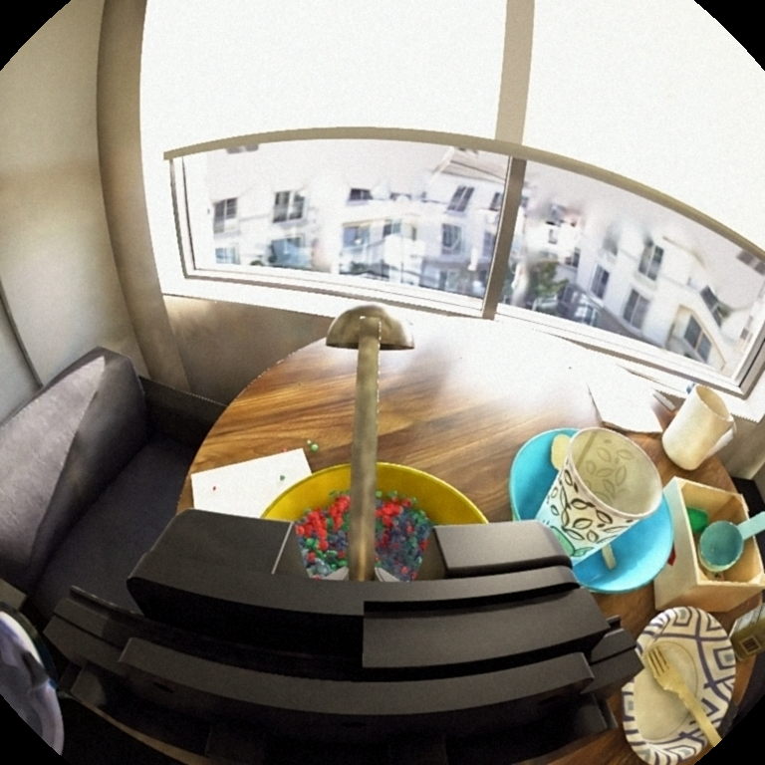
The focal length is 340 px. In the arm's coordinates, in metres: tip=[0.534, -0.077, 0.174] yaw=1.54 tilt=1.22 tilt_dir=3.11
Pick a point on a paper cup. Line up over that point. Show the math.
Paper cup: at (609, 466)
Spot straight below the gripper: (357, 616)
Gap right in the image: about 0.211 m
Gap up in the image: about 0.090 m
Image right, in the arm's axes = (cos(yaw), sin(yaw)) = (cos(1.54), sin(1.54)) = (0.031, 1.000)
Image up, in the arm's axes = (-sin(yaw), cos(yaw)) = (-1.000, 0.031)
Move = gap right * image right + gap up * image up = 0.211 * (0.031, 1.000) + 0.090 * (-1.000, 0.031) = (-0.083, 0.214) m
Goal = tip + move = (0.534, -0.077) + (-0.083, 0.214) = (0.451, 0.137) m
Distance to move = sqrt((-0.083)^2 + 0.214^2) = 0.230 m
Lined up to begin with (within 0.02 m)? 0.230 >= 0.02, so no
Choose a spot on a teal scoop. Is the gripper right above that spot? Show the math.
Teal scoop: at (712, 546)
Spot straight below the gripper: (357, 616)
Gap right in the image: about 0.410 m
Gap up in the image: about 0.004 m
Image right, in the arm's axes = (cos(yaw), sin(yaw)) = (cos(1.54), sin(1.54)) = (0.031, 1.000)
Image up, in the arm's axes = (-sin(yaw), cos(yaw)) = (-1.000, 0.031)
Move = gap right * image right + gap up * image up = 0.410 * (0.031, 1.000) + 0.004 * (-1.000, 0.031) = (0.009, 0.410) m
Goal = tip + move = (0.534, -0.077) + (0.009, 0.410) = (0.543, 0.333) m
Distance to move = sqrt(0.009^2 + 0.410^2) = 0.410 m
Lined up (within 0.02 m)? 0.410 >= 0.02, so no
